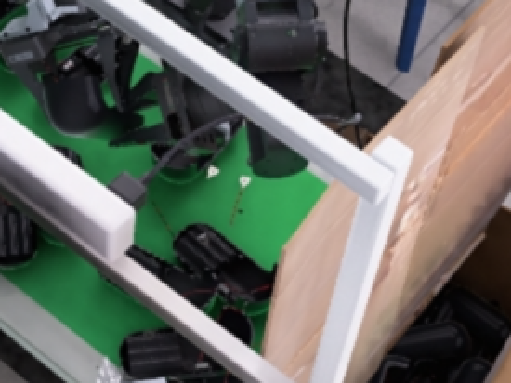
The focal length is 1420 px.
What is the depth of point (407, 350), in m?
2.194
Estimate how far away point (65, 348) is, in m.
1.478
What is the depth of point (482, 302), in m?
2.262
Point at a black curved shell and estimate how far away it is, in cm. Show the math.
Location: (78, 110)
Opposite edges: (78, 137), (97, 76)
Apparent size = √((97 − 78)² + (137 − 76)²) = 64 px
True size ≈ 6.3 cm
Depth = focal length × true size ÷ apparent size = 1420 × 6.3 ÷ 64 = 139.8 cm
